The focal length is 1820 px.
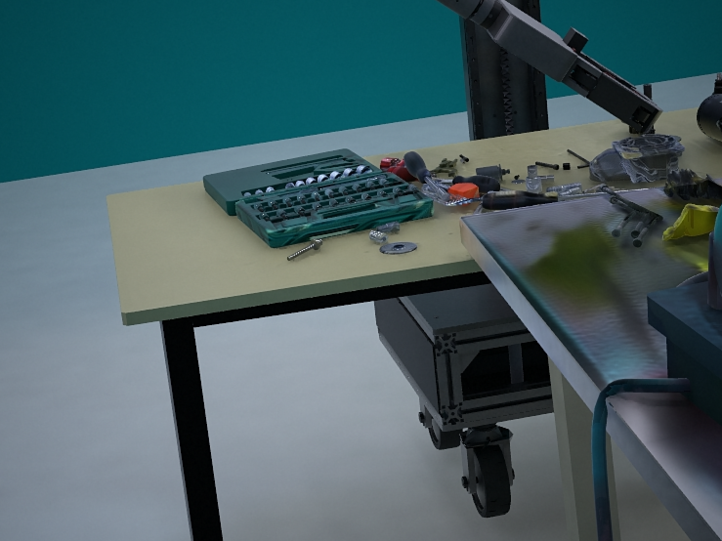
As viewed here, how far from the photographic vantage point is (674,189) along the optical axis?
91.89 inches

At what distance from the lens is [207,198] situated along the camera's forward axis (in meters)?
2.786

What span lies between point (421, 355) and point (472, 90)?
0.506m

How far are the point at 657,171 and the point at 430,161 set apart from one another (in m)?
0.404

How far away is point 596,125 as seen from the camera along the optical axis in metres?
2.979

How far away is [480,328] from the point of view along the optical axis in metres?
3.060

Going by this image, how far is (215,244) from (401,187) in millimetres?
292

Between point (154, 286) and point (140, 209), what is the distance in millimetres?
404

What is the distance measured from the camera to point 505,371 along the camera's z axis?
331.3cm

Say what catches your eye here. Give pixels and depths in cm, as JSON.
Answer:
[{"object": "yellow cloth", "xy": [690, 218], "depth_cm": 216.0}, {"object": "grey cast housing", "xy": [660, 161], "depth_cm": 261.0}]

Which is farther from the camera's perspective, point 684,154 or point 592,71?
point 684,154

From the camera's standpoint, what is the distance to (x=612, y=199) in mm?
2337

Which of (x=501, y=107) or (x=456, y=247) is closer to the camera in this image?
(x=456, y=247)

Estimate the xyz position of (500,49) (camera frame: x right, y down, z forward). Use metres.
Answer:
(0.253, -0.401, 3.302)

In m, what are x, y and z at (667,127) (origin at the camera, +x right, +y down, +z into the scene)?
(0.491, -0.229, 2.917)

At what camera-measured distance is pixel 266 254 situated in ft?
8.110

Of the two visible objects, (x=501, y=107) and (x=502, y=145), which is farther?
(x=501, y=107)

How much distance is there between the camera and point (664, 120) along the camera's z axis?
2963 millimetres
